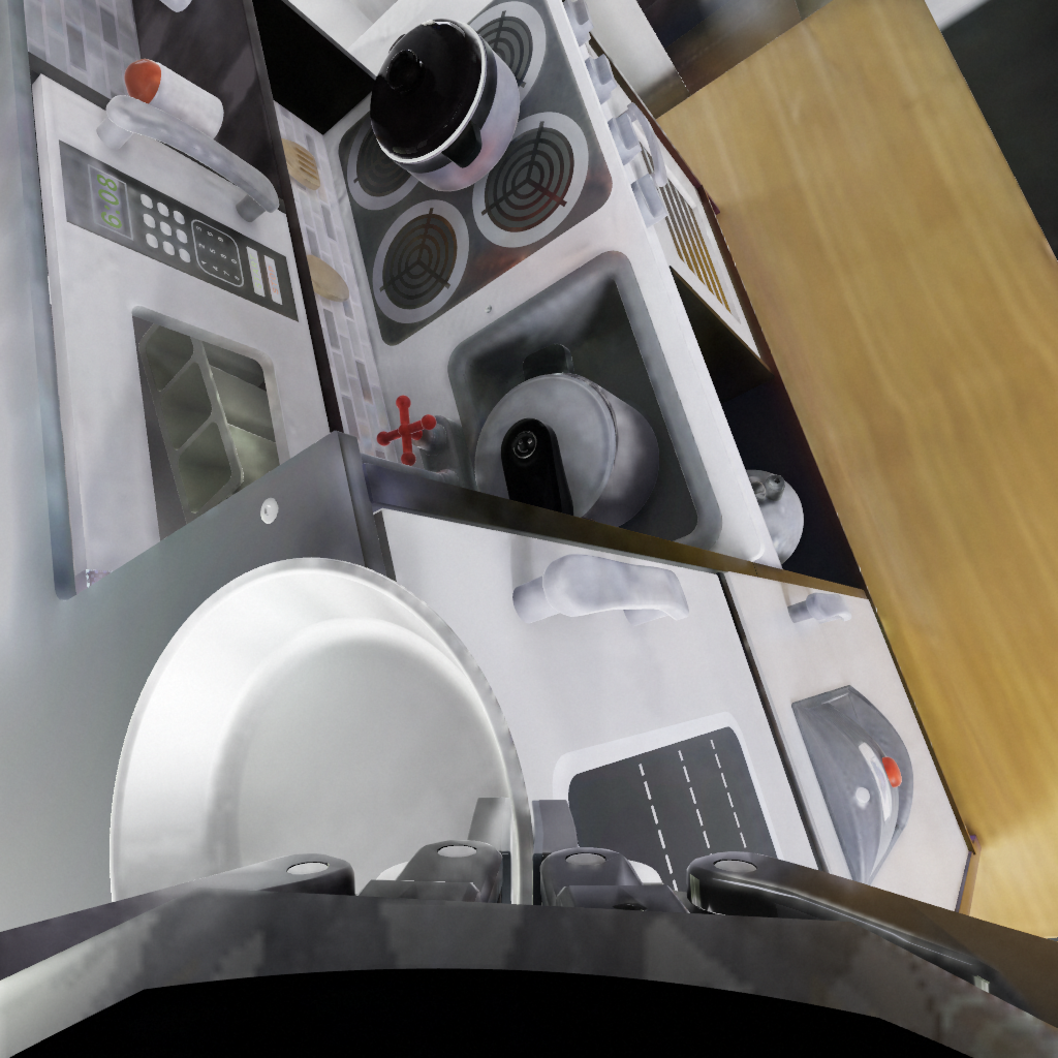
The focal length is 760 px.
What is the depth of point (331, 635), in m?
0.191
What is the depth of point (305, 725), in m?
0.193
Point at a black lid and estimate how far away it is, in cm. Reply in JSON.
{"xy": [444, 83], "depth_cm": 60.9}
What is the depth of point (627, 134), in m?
0.662
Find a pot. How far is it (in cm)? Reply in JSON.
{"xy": [486, 125], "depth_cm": 62.9}
